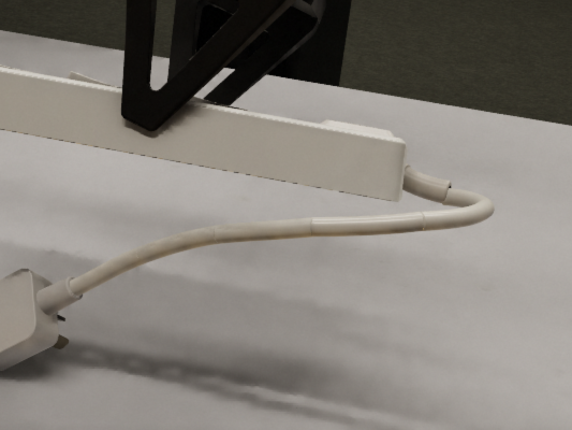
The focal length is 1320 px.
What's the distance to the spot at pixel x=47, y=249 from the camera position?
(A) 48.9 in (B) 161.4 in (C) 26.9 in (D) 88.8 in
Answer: C
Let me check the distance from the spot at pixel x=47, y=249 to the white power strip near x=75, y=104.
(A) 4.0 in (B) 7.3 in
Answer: B
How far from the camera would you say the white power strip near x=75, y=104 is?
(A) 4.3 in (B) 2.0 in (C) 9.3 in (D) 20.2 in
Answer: D
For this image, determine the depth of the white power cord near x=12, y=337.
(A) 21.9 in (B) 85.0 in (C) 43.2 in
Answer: A
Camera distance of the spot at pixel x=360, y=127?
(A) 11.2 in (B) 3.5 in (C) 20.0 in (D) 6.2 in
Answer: C
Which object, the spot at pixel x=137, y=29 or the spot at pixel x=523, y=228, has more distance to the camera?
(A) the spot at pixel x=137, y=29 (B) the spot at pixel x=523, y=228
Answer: B
